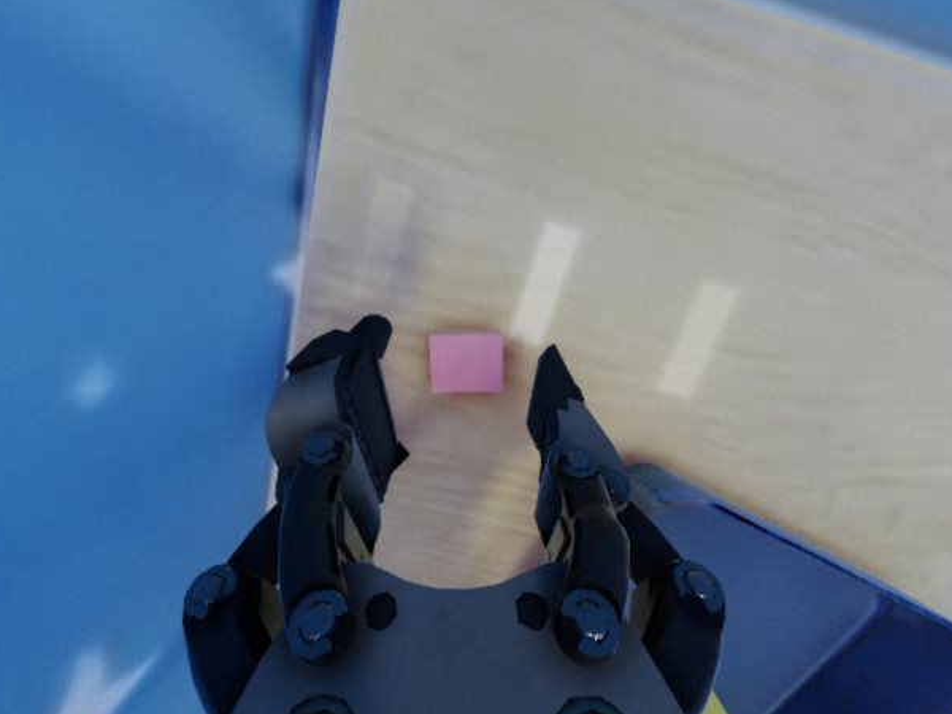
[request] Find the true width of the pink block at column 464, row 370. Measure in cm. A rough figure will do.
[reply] About 3 cm across.
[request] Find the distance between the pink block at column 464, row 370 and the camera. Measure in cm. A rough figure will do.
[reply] 14 cm, roughly.
